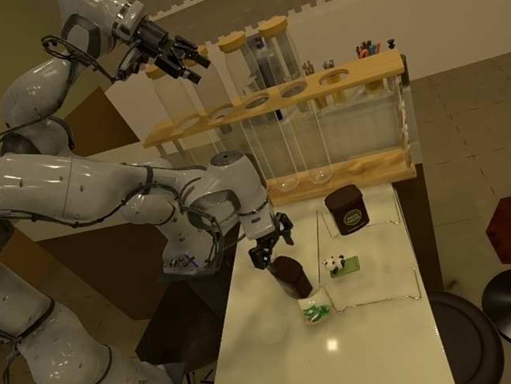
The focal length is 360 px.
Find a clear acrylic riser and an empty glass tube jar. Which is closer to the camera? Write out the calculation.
Clear acrylic riser: pixel (379, 238), depth ≈ 94.7 cm
Empty glass tube jar: pixel (308, 135), depth ≈ 122.4 cm
Compare the depths: 94.7 < 122.4
Answer: clear acrylic riser
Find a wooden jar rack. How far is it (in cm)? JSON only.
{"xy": [364, 70], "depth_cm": 109.1}
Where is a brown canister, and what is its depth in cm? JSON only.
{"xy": [299, 288], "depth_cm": 100.8}
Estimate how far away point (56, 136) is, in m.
1.053
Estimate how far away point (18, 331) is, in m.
0.663
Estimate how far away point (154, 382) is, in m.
0.924
